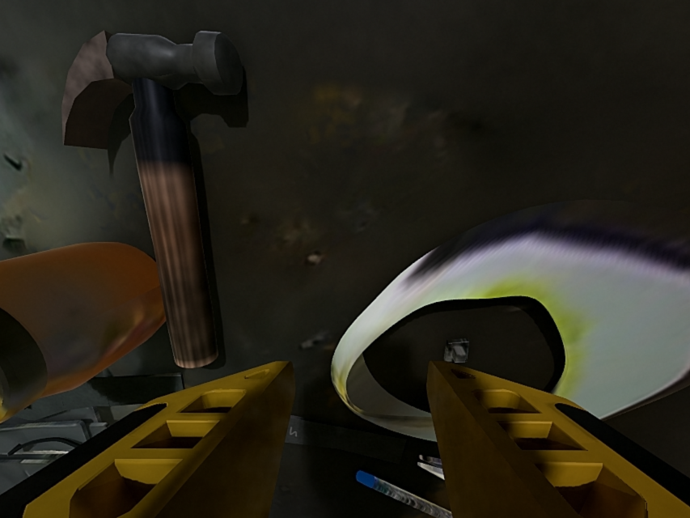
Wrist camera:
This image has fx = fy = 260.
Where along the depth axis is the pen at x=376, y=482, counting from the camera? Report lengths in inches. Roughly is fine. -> Approximately 9 in.
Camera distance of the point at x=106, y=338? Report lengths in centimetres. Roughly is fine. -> Approximately 15 cm.
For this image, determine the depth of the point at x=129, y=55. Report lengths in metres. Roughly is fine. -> Approximately 0.14 m.
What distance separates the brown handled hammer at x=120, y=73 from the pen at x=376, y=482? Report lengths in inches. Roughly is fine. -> Approximately 13 in.
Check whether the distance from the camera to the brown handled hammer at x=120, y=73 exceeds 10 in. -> No.
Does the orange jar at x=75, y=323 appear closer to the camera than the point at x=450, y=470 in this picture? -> No.
